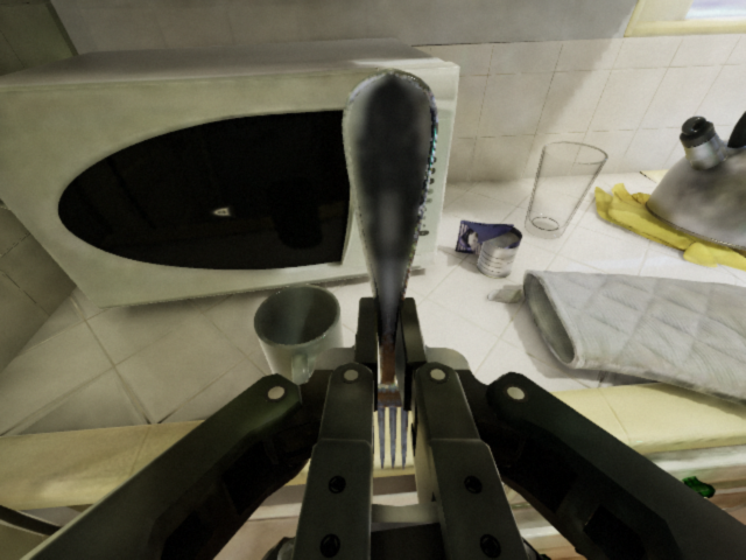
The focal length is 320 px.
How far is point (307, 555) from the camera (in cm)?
4.8
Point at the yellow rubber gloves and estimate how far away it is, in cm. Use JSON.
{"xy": [627, 204], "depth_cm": 61.1}
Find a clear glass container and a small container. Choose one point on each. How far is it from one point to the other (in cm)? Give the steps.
Clear glass container: at (546, 210), depth ≈ 51.1 cm
Small container: at (502, 253), depth ≈ 44.3 cm
Difference in the image plane ≈ 12.2 cm
Depth difference = 51.1 - 44.3 = 6.8 cm
Straight-line distance = sqrt(difference in the image plane^2 + depth difference^2) = sqrt(12.2^2 + 6.8^2) = 14.0 cm
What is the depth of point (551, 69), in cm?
58.3
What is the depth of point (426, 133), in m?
0.079
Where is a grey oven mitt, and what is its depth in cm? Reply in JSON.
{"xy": [568, 308], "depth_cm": 35.7}
